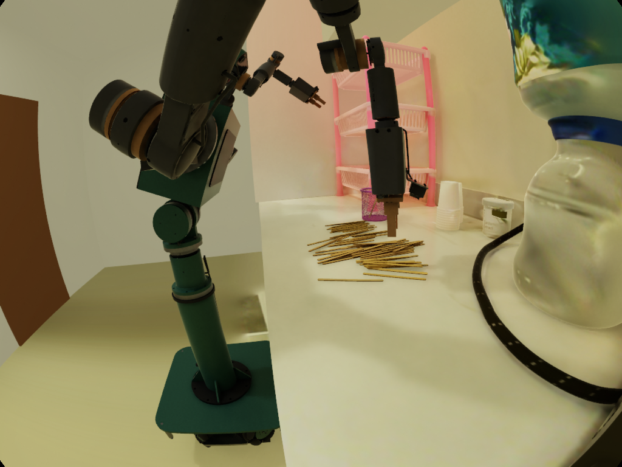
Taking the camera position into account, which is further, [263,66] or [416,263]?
[263,66]

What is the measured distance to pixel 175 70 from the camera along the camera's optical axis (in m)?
0.183

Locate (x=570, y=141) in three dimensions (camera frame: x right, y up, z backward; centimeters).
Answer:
(35.2, 12.5, -22.0)

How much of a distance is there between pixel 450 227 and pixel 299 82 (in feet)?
2.647

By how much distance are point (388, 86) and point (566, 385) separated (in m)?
0.422

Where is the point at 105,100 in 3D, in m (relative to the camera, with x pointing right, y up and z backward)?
(-0.268, 0.174, -0.243)

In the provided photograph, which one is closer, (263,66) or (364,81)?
(263,66)

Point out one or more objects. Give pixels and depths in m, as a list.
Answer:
- black braided hose (493, 323): 0.246 m
- purple mesh cup (373, 219): 0.800 m
- pink basket rack (429, 115): 0.865 m

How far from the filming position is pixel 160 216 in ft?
2.069

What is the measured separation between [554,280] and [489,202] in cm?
35.8

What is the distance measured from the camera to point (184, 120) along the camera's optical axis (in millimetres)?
249

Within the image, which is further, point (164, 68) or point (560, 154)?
point (560, 154)

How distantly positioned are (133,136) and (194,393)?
94.1cm

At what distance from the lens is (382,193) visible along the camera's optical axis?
0.335 metres

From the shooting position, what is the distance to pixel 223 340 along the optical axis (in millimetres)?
838

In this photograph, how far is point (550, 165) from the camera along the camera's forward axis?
10.16 inches

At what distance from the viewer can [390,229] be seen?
1.282 feet

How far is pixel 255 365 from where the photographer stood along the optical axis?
3.283ft
